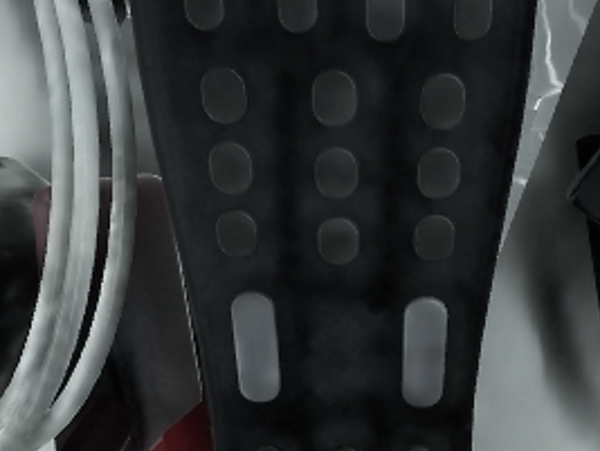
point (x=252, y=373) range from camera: 98 mm
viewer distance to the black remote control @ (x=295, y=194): 90 mm
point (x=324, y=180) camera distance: 88 mm
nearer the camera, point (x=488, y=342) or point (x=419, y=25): point (x=419, y=25)
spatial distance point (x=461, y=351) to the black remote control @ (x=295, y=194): 35 mm
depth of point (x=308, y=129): 88 mm
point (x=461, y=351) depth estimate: 95 mm
